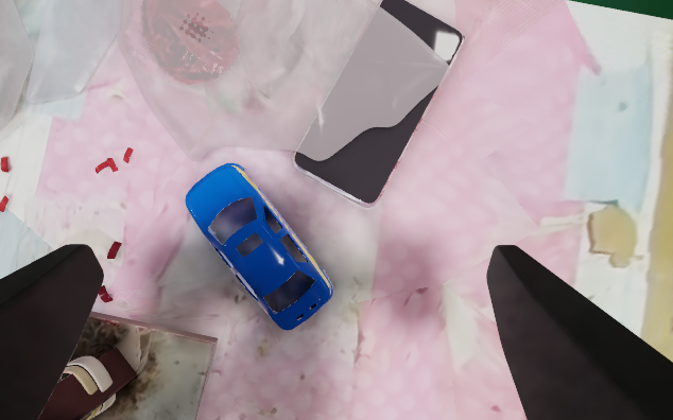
Q1. point (48, 322) vs point (424, 25), which is further away
Answer in a sentence.
A1. Point (424, 25) lies farther out.

Q2. point (654, 9) vs point (281, 269), which is further away
Answer in a sentence.
A2. Point (654, 9) lies farther out.

Q3. point (20, 321) vs point (73, 415), which is further away
Answer in a sentence.
A3. Point (73, 415) lies farther out.

Q4. Find the depth of point (73, 289). Measure in millimeters. Tell me briefly.
A4. About 77 mm from the camera.

Q5. If you measured straight from point (654, 9) to point (73, 289) with a ruler, what would you get, in millimeters? Tell me briefly.
A5. Around 453 mm.

